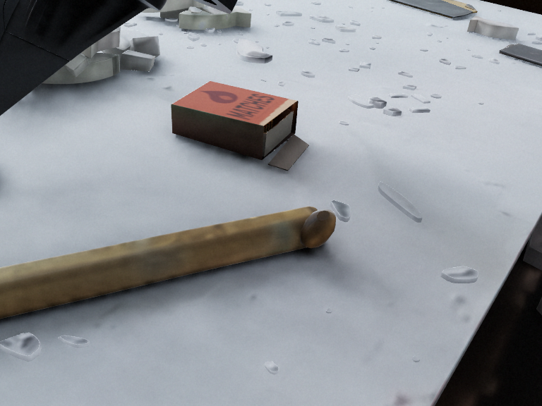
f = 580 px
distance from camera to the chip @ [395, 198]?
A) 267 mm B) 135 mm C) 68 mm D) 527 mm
A
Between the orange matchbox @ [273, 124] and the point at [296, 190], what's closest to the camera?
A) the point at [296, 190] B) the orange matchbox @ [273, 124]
A
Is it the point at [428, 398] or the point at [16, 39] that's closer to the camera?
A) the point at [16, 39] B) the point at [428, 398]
B
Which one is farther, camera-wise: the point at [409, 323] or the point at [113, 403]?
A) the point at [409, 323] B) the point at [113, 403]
A
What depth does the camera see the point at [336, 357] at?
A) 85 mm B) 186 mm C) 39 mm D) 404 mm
B
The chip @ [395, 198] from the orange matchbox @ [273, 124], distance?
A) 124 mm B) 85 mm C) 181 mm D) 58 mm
B
